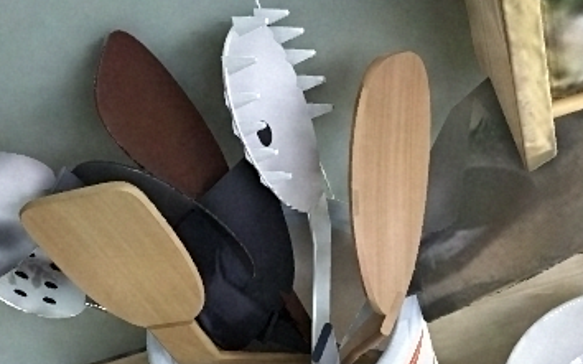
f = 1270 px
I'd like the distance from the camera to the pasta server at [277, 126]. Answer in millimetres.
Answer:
626
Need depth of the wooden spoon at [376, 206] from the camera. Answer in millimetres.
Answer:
567
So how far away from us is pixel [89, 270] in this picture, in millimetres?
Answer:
584
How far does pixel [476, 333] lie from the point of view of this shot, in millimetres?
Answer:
802
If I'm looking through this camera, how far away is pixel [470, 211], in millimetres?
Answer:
621
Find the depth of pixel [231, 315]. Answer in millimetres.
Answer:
651
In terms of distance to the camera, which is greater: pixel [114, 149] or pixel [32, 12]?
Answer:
pixel [114, 149]
